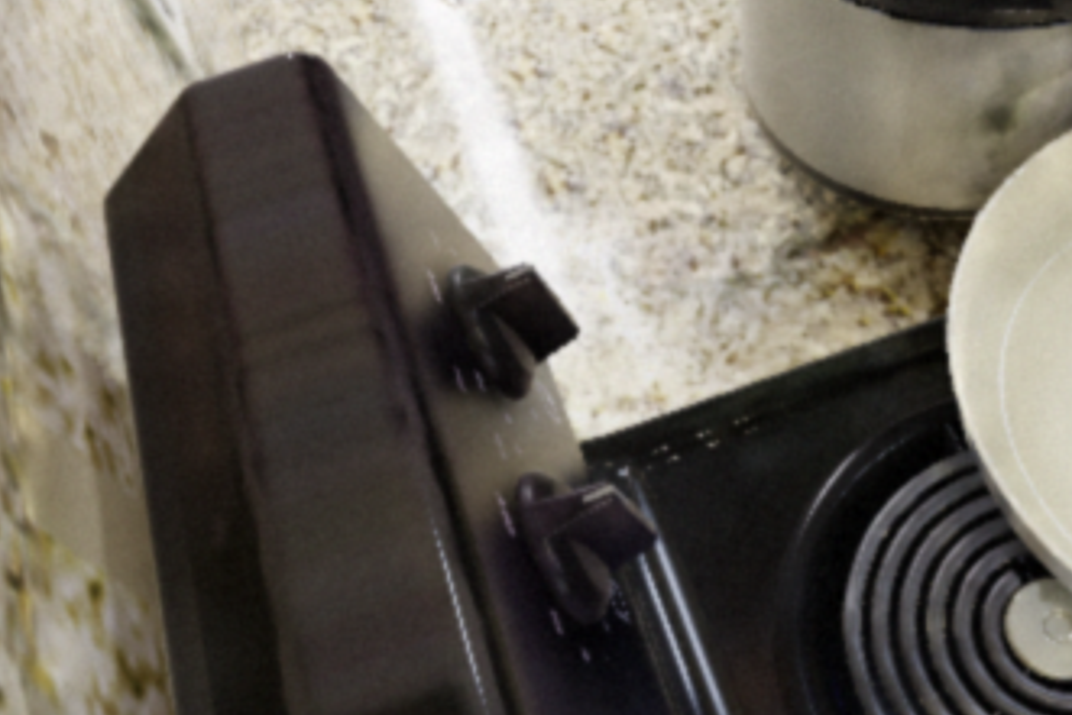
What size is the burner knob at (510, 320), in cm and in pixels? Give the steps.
Physical size ≈ 4.0 cm
Edges: (463, 262), (543, 361)
Size in pixels = sqrt((543 - 463)^2 + (361 - 262)^2) = 127 px
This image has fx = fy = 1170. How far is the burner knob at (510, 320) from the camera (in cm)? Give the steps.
Depth = focal length * physical size / size in pixels = 1170 * 4.0 / 127 = 36.9 cm
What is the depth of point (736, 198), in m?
0.702
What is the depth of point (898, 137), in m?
0.605
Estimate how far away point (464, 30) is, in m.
0.790
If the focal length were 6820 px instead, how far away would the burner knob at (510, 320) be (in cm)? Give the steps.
Depth = focal length * physical size / size in pixels = 6820 * 4.0 / 127 = 214.8 cm
